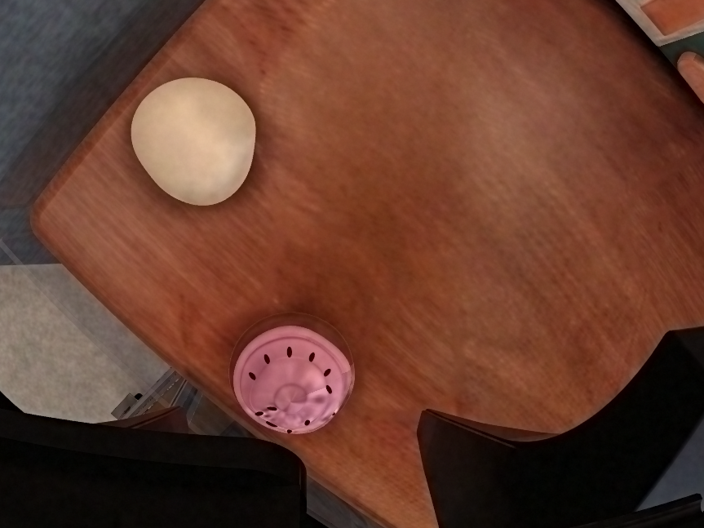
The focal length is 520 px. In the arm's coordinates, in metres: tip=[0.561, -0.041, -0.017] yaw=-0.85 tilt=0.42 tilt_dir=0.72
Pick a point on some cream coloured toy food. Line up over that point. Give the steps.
Cream coloured toy food: at (203, 118)
Going straight down, the gripper lands at: (302, 384)
Error right in the picture ≈ -0.040 m
Error up in the picture ≈ 0.096 m
Picture right, in the arm's axes = (cos(yaw), sin(yaw)) = (cos(-0.85), sin(-0.85)) = (0.660, -0.751)
Picture up, in the arm's axes = (-sin(yaw), cos(yaw)) = (0.751, 0.660)
Move = error right * picture right + error up * picture up = -0.040 * (0.660, -0.751) + 0.096 * (0.751, 0.660) = (0.046, 0.093) m
New position = tip + move = (0.561, -0.041) + (0.046, 0.093) = (0.607, 0.052) m
Length of the move = sqrt(0.046^2 + 0.093^2) = 0.104 m
Lined up already (within 0.02 m)? 0.104 >= 0.02, so no
